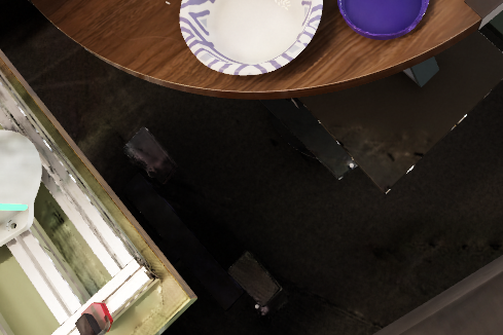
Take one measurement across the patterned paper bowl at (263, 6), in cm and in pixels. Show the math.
True size ≈ 14.6 cm
Edge pixels: (180, 8), (321, 8)
Size in pixels = 321 - 180 = 141 px
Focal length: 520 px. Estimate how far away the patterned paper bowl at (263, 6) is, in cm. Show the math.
Distance = focal length × true size / size in pixels = 520 × 14.6 / 141 = 53.8 cm
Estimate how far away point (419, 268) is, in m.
1.478
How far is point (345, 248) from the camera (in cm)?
151.7
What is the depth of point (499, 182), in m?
1.523
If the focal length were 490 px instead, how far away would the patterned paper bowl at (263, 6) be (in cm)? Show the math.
Distance = focal length × true size / size in pixels = 490 × 14.6 / 141 = 50.7 cm
